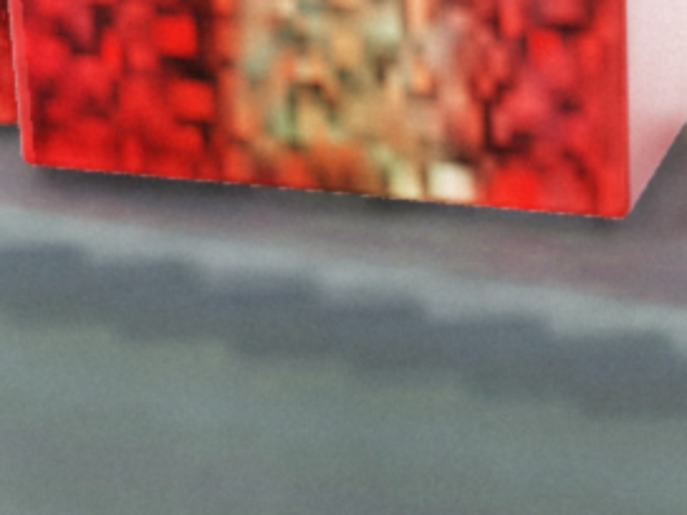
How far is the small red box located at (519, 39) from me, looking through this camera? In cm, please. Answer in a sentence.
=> The estimated depth of the small red box located at (519, 39) from the camera is 41.5 centimetres.
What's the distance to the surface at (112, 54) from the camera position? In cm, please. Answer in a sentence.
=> The z-distance from the camera to the surface at (112, 54) is 42.8 centimetres.
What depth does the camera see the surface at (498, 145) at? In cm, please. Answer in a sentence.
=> The photo places the surface at (498, 145) at a depth of 42.0 centimetres.
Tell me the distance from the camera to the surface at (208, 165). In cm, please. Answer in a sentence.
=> The distance from the camera to the surface at (208, 165) is 43.0 centimetres.
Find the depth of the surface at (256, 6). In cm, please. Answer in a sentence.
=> The estimated depth of the surface at (256, 6) from the camera is 42.2 centimetres.
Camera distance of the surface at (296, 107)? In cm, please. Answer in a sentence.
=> The camera is separated from the surface at (296, 107) by 42.5 centimetres.
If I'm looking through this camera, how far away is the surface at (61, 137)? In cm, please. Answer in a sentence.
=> The estimated depth of the surface at (61, 137) from the camera is 43.4 centimetres.
